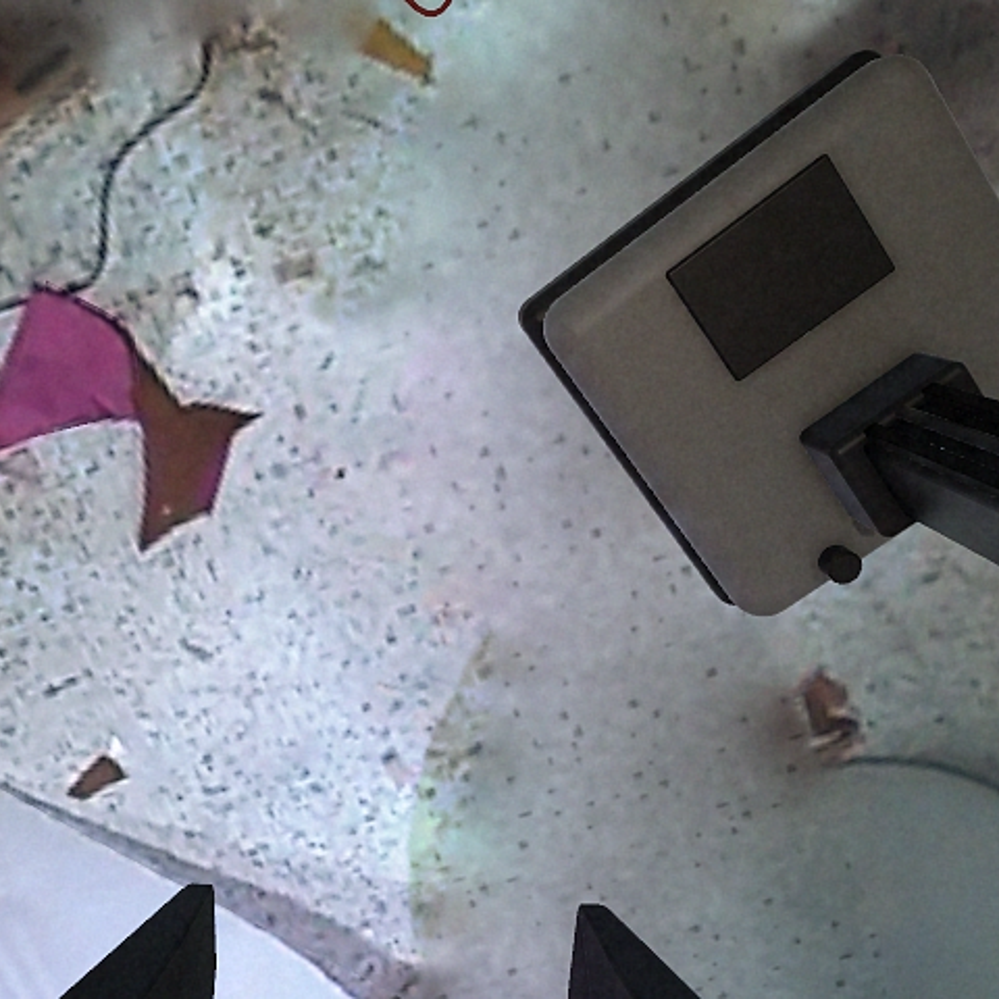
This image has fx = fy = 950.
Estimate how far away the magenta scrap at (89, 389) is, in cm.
120.5
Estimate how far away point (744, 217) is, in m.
1.00
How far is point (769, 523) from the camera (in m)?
1.10
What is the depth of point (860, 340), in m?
1.04
